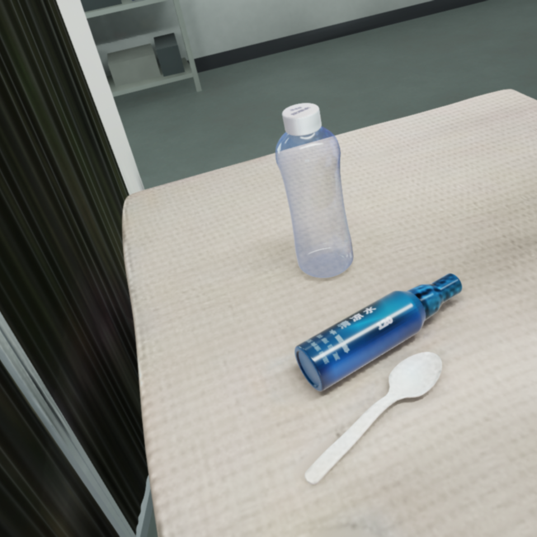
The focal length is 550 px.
what length is the blue bottle seen at (325, 362)
roughly 11.0 cm
Jaw opening for the blue bottle seen at (325, 362)?
roughly 3.9 cm
How wide is the translucent bottle seen at (318, 194), for grasping purposes?
roughly 5.0 cm
Could you estimate how far the white plastic spoon is from the camera?
roughly 42.0 cm
What is the depth value of the blue bottle seen at (325, 362)?
roughly 40.5 cm
